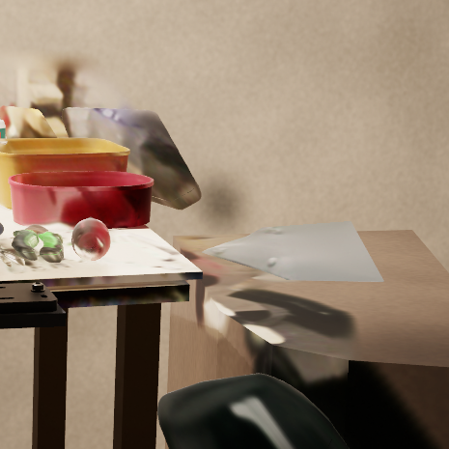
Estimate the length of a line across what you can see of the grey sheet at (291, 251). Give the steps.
Real size ≈ 20.0 cm
Edge pixels: (203, 251), (367, 251)
Size in pixels = 367 - 203 = 164 px
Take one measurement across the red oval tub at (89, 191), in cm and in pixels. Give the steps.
Real size ≈ 17.0 cm
Edge pixels: (11, 200), (151, 200)
Size in pixels = 151 - 11 = 140 px
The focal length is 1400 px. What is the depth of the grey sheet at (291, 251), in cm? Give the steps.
Distance from the camera = focal length * real size / size in pixels = 1400 * 20.0 / 164 = 170.7 cm
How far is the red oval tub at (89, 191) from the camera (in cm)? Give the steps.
Distance from the camera = focal length * real size / size in pixels = 1400 * 17.0 / 140 = 170.0 cm
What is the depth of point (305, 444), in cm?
143.2
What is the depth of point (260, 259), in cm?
168.3
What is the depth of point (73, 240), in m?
1.487
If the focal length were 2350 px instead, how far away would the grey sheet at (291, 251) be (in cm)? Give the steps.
Distance from the camera = focal length * real size / size in pixels = 2350 * 20.0 / 164 = 286.6 cm
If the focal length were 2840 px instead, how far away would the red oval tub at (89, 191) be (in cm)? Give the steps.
Distance from the camera = focal length * real size / size in pixels = 2840 * 17.0 / 140 = 344.9 cm
